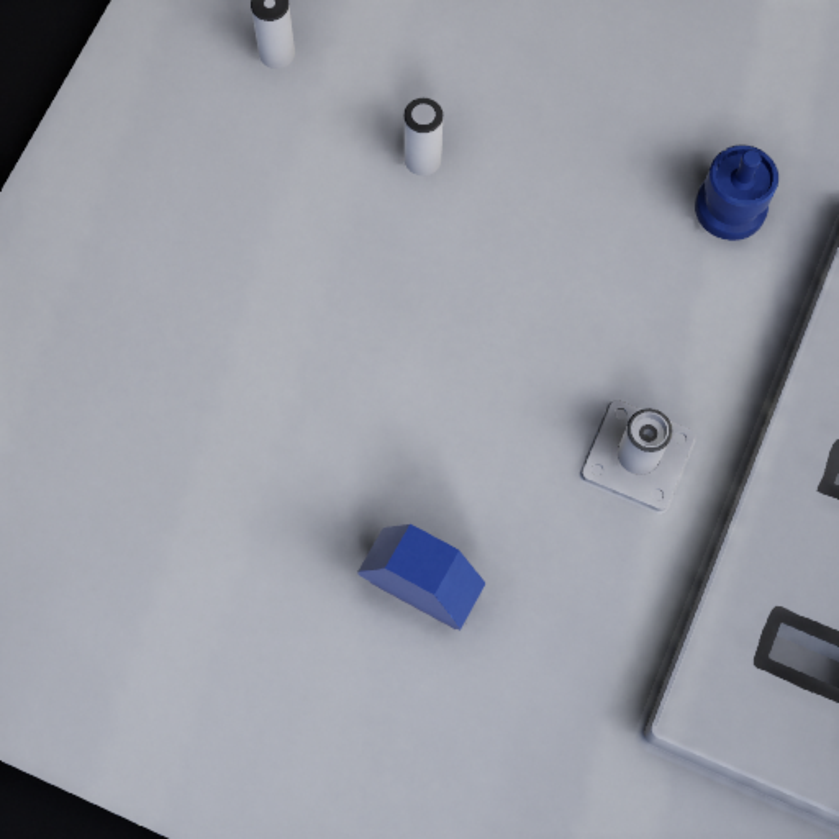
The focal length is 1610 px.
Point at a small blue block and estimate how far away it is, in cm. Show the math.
Pixel: (430, 574)
Opposite edges: (373, 544), (476, 600)
Size in the image = √((476 − 373)² + (600 − 544)²) = 117 px
Physical size ≈ 2.1 cm
Distance = focal length × physical size / size in the image = 1610 × 2.1 / 117 = 28.9 cm
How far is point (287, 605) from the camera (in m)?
0.302
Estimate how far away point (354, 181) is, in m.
0.330
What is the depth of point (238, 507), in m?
0.308
